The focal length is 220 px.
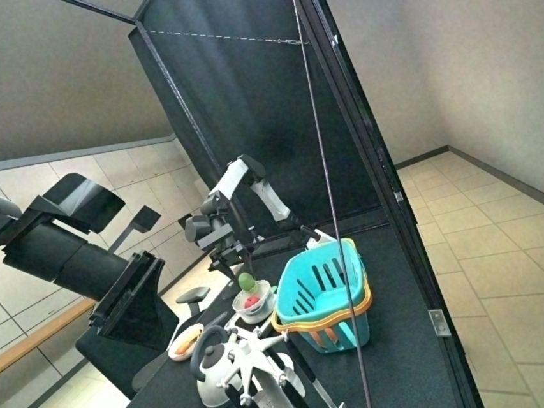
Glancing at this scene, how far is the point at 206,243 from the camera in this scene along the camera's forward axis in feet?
1.810

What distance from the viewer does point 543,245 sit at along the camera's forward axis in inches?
49.61

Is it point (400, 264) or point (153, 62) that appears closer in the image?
point (400, 264)

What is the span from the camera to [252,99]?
3.275 ft

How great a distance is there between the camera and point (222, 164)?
1.181m

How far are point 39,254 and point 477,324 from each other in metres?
1.584

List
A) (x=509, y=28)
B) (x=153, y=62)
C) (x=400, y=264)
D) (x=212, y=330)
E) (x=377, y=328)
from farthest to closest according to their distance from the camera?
(x=509, y=28), (x=153, y=62), (x=400, y=264), (x=212, y=330), (x=377, y=328)

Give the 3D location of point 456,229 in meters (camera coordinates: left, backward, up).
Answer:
(-1.452, -1.732, -0.196)

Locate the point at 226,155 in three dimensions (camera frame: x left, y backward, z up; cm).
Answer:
(24.4, -114.8, 25.9)

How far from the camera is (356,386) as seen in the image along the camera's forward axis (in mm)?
364

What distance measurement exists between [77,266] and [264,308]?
16.34 inches

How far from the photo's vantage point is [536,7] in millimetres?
996

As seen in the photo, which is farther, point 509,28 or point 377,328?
point 509,28

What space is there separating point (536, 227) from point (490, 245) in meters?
0.280

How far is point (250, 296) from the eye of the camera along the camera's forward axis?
66.6cm

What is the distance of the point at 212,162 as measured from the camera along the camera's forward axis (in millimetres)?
1171

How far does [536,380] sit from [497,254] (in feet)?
2.529
